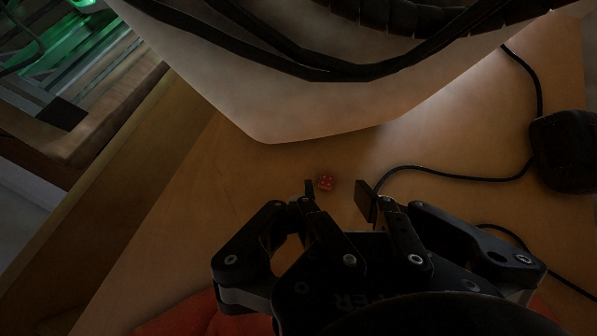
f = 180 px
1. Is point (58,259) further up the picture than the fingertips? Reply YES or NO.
NO
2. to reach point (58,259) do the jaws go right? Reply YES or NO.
NO
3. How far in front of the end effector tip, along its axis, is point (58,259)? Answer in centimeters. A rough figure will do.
~5 centimeters
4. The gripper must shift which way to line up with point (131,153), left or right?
left
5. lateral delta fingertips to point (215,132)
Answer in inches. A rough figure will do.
left 5 inches
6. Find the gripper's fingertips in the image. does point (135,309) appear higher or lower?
lower
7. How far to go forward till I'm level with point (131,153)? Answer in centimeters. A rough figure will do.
~14 centimeters
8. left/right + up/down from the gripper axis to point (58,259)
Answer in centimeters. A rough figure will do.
left 38 centimeters; down 13 centimeters
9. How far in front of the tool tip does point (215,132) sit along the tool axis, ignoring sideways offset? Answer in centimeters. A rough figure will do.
~8 centimeters
